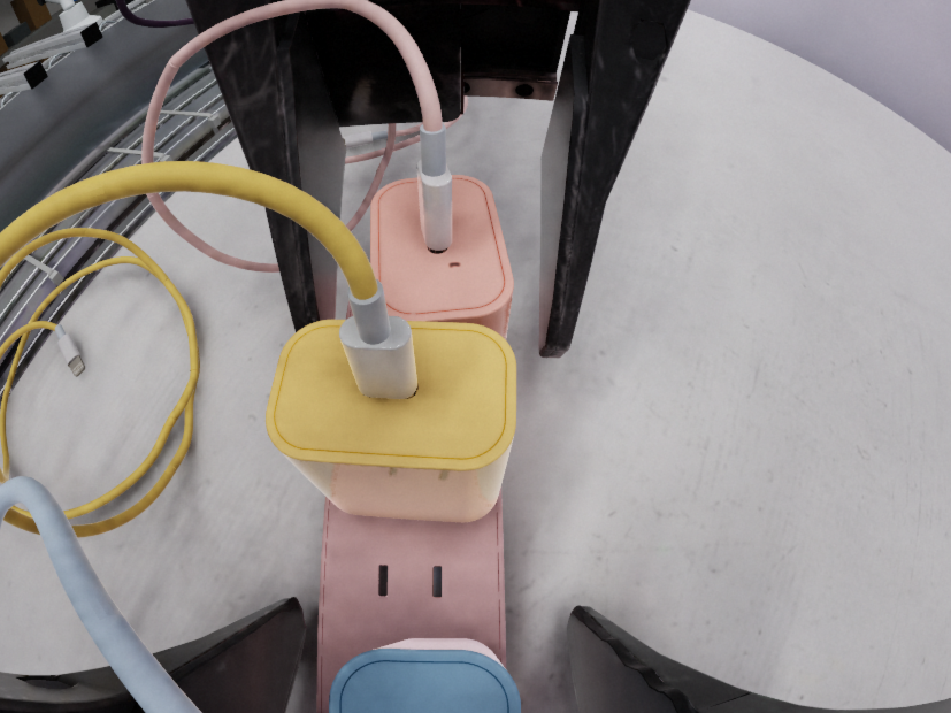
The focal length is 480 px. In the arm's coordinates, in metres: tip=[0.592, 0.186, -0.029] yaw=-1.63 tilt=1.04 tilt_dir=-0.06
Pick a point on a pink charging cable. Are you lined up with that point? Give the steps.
Pink charging cable: pixel (278, 9)
Spot straight below the gripper: (436, 605)
Error right in the picture ≈ -0.028 m
Error up in the picture ≈ 0.095 m
Picture right, in the arm's axes = (cos(yaw), sin(yaw)) = (cos(-1.63), sin(-1.63)) = (-0.059, -0.998)
Picture up, in the arm's axes = (-sin(yaw), cos(yaw)) = (0.998, -0.059)
Move = error right * picture right + error up * picture up = -0.028 * (-0.059, -0.998) + 0.095 * (0.998, -0.059) = (0.096, 0.022) m
New position = tip + move = (0.592, 0.186) + (0.096, 0.022) = (0.688, 0.208) m
Distance to move = sqrt(0.096^2 + 0.022^2) = 0.098 m
Lined up (within 0.02 m)? 0.098 >= 0.02, so no
